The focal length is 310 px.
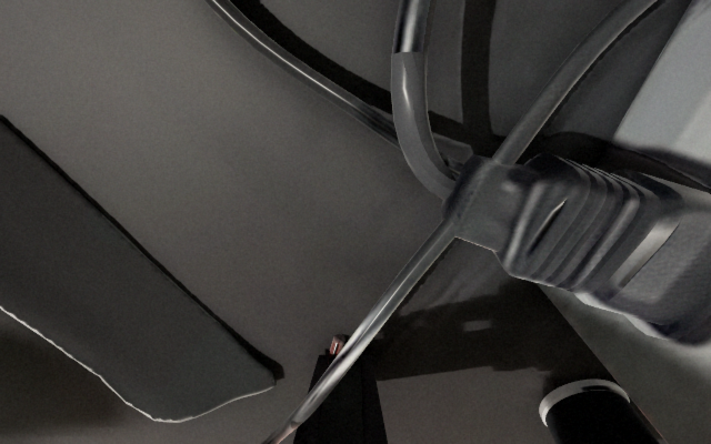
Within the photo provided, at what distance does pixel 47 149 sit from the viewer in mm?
93

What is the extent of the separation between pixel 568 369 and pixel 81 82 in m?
0.207

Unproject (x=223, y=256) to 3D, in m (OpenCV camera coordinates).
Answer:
(-0.047, 0.013, 0.112)

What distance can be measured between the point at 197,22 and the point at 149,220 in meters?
0.064

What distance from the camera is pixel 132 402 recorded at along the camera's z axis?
152 mm

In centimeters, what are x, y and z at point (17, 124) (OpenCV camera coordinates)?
(-9.7, -2.8, 9.0)

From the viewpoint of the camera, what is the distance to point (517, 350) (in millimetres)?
135

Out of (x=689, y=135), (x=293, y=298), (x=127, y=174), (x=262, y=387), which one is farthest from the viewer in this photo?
(x=262, y=387)

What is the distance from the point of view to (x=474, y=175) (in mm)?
57

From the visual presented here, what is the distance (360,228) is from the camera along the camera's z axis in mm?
106

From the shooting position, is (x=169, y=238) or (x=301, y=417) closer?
(x=301, y=417)

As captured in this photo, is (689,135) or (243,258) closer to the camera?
(689,135)

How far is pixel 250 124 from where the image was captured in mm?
89

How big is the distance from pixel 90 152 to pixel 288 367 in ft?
0.366

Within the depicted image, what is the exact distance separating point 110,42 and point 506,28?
0.325 feet

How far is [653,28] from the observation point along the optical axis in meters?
0.077

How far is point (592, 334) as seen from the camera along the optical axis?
0.289 feet
